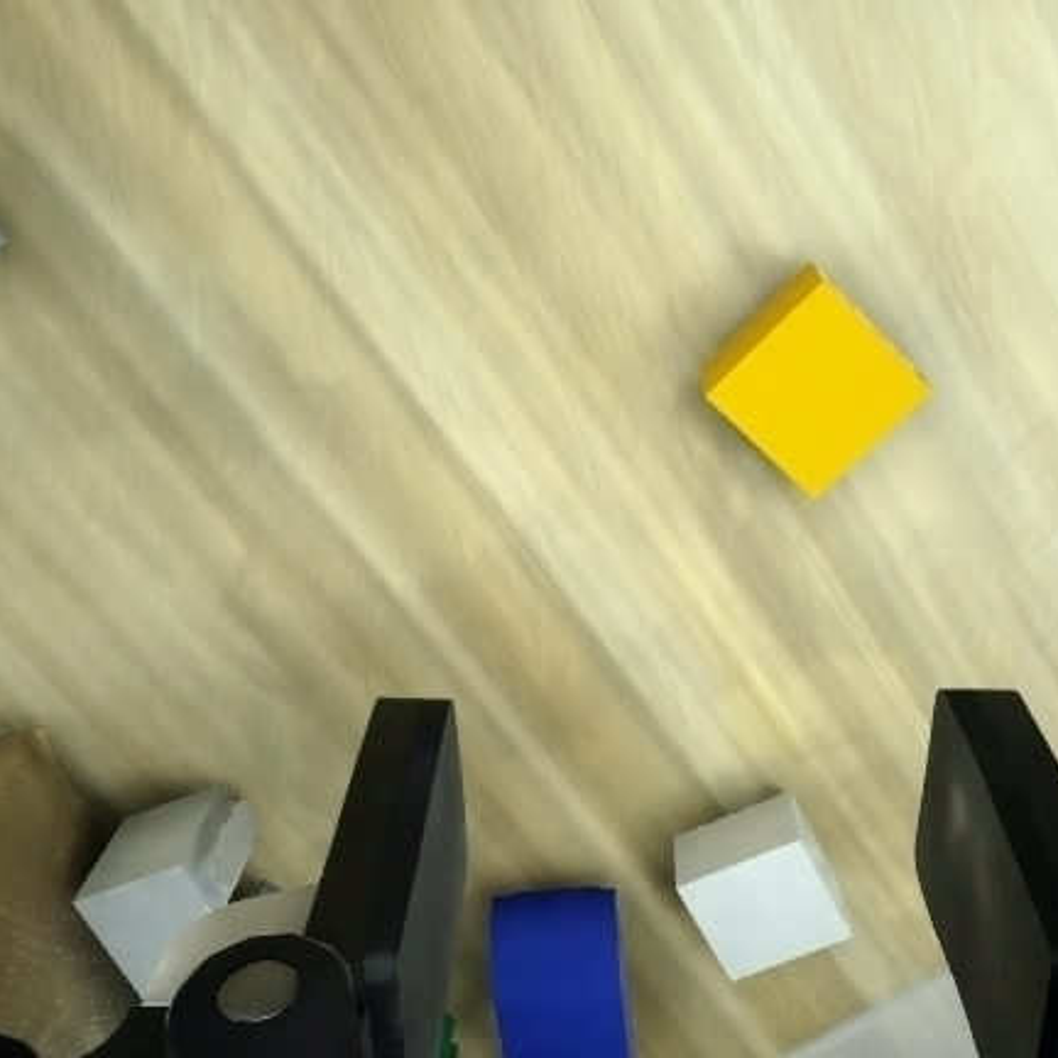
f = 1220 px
| the white block at (757, 895) physical width | 3.7 centimetres. |
| width of the orange block at (804, 344) | 3.3 centimetres. |
| nearest pick (the orange block at (804, 344), the white block at (757, 895)) | The orange block. |
